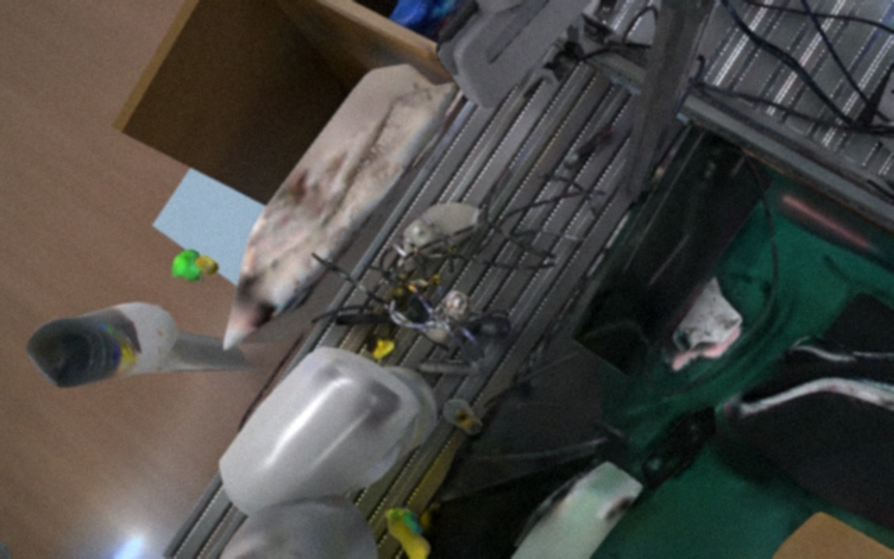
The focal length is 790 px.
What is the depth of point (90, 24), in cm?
206.2
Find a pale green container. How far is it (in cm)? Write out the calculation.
Position in the image: (563, 528)
Opposite edges: (553, 503), (602, 541)
Span in pixels = √((602 - 553)² + (541 - 503)²) = 62 px
Actual span ≈ 7.8 cm
Depth = focal length · actual span / span in pixels = 790 · 7.8 / 62 = 99.4 cm
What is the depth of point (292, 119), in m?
1.71
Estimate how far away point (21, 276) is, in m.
2.02
